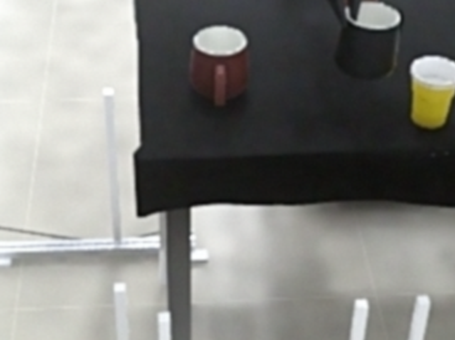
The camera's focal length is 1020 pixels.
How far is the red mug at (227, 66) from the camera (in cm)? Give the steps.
Physical size ≈ 8.9 cm
Edges: (190, 66), (248, 66)
Apparent size = 248 - 190 = 58 px
Distance from the camera = focal length · physical size / apparent size = 1020 · 8.9 / 58 = 156.5 cm
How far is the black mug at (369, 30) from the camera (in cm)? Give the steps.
Physical size ≈ 12.5 cm
Edges: (361, 80), (374, 3)
Apparent size = √((374 - 361)² + (80 - 3)²) = 78 px
Distance from the camera = focal length · physical size / apparent size = 1020 · 12.5 / 78 = 163.5 cm
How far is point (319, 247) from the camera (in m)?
2.42
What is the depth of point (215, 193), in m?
1.52
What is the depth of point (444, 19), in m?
1.79
